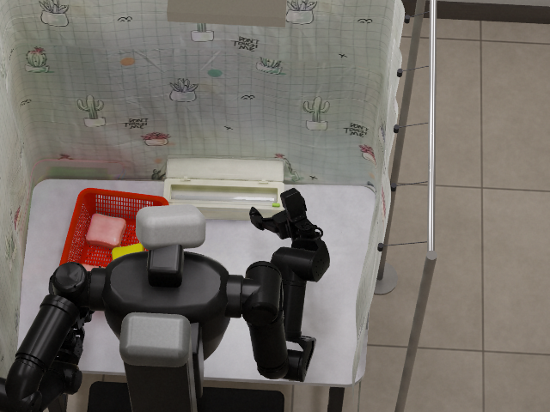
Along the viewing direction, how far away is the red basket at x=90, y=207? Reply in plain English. Maybe 4.64 metres.
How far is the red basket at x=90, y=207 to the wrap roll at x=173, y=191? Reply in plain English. approx 0.23 metres
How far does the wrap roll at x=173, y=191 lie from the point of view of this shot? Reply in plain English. Somewhere near 4.65 metres.
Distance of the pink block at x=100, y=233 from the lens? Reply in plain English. 4.61 metres or so.
